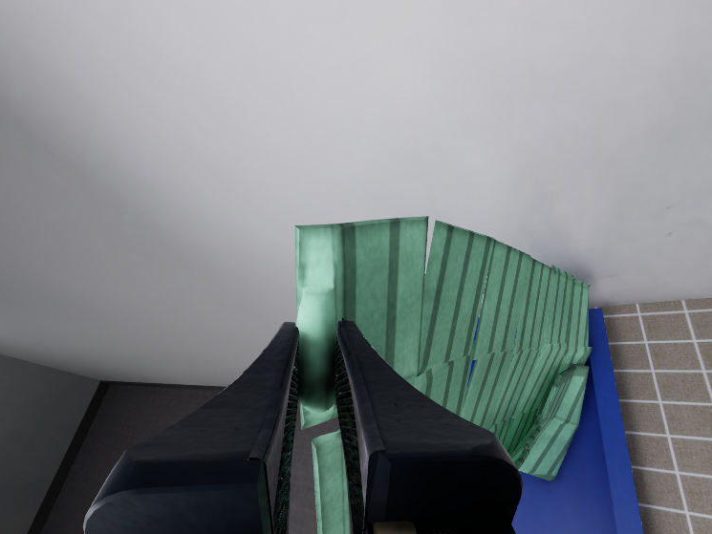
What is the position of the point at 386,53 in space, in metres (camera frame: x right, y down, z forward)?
(0.022, -0.158, 0.269)

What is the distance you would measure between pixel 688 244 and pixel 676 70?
0.231m

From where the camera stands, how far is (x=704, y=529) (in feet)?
1.219

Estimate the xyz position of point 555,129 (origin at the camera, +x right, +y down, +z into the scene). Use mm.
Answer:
(165, -113, 303)

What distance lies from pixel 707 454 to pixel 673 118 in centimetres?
37.9

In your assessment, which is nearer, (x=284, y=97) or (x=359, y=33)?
(x=359, y=33)

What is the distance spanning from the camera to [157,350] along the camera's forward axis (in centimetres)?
133.5

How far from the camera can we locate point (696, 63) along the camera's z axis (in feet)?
0.818

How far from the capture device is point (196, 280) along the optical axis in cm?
68.3

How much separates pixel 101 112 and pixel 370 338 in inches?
15.10

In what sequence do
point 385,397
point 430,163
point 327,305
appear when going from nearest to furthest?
point 385,397 < point 327,305 < point 430,163

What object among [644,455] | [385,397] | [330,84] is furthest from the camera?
[644,455]

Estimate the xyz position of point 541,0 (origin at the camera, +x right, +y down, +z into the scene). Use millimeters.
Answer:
(114, -165, 231)

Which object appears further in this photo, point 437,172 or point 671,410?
point 671,410

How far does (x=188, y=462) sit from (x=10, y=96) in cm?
49.5

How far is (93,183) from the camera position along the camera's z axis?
45.9cm

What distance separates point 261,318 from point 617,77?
743 millimetres

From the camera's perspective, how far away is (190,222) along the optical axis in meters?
0.504

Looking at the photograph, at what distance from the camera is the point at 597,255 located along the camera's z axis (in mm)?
436

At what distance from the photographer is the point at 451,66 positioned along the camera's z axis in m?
0.271

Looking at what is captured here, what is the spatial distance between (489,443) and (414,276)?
119 mm

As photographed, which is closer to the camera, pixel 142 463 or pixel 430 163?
pixel 142 463

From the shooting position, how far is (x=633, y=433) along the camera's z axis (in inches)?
17.36
